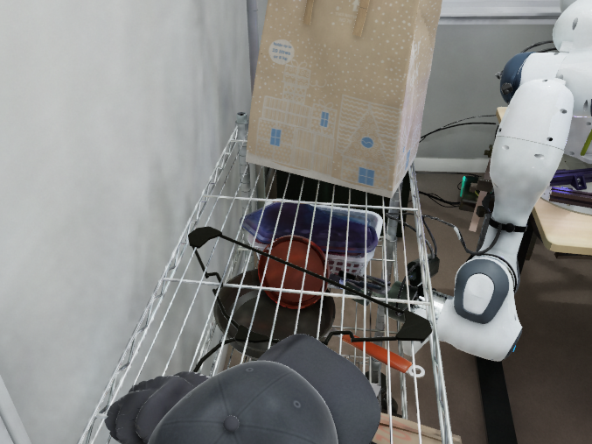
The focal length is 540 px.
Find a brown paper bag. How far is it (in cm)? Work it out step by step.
Pixel: (325, 83)
Opposite edges: (258, 52), (428, 80)
Size in pixels = sqrt((428 - 258)^2 + (80 - 52)^2) = 172 px
Physical size ≈ 31.5 cm
Depth = focal length * physical size / size in pixels = 540 * 31.5 / 172 = 98.9 cm
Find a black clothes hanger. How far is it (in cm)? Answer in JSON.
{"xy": [198, 236], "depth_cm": 88.9}
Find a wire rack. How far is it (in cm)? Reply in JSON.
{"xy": [389, 254], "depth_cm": 138.1}
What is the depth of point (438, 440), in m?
0.88
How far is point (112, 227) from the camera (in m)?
0.90
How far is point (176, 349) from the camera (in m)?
1.33
